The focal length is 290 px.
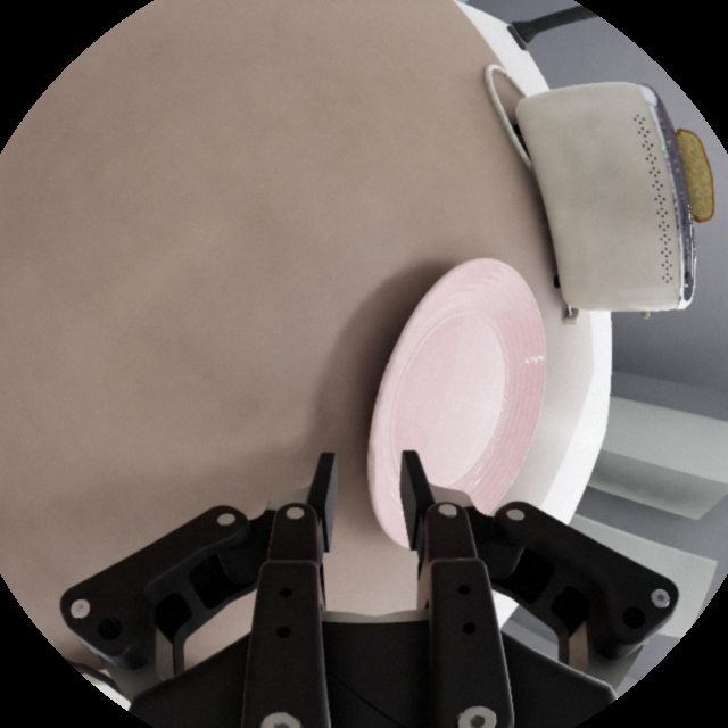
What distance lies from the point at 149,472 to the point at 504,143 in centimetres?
36.7

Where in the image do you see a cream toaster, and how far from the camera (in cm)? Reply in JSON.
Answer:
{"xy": [585, 145], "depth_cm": 16.0}

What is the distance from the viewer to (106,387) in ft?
0.257

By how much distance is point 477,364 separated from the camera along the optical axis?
19.6cm

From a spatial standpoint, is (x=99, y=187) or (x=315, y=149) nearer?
(x=99, y=187)

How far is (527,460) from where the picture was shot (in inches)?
12.32

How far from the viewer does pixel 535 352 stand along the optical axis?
222mm

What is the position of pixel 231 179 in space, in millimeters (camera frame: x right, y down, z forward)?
(-54, -76, 94)

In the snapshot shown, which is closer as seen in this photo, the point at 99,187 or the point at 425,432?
the point at 99,187

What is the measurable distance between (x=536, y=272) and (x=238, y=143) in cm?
28.7

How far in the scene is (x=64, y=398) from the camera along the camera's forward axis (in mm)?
67

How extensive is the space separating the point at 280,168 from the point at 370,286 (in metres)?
0.072

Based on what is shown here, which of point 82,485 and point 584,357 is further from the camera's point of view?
point 584,357

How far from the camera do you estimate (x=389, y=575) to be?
0.623 ft

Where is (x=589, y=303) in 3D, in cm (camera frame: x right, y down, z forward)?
(25.6, -6.9, 25.3)

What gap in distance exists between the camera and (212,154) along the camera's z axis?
0.086 m

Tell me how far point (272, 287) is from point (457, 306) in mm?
116

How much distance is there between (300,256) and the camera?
11.8cm
